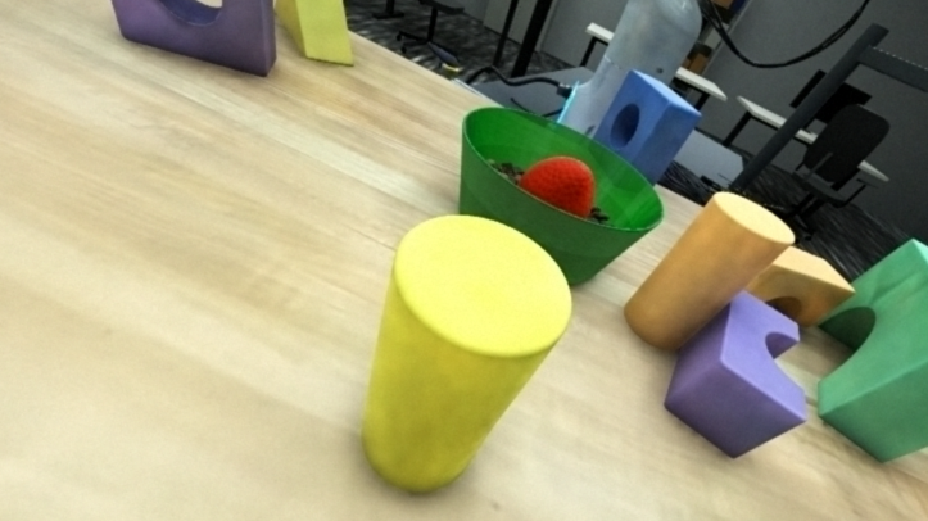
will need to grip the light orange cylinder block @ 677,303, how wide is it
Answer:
About 37mm, judging by the image.
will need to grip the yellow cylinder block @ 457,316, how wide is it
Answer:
About 34mm, judging by the image.
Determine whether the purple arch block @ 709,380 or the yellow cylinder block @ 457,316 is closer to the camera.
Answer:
Pretty sure it's the yellow cylinder block.
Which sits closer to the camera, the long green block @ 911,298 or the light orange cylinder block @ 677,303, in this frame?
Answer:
The light orange cylinder block is the nearer one.
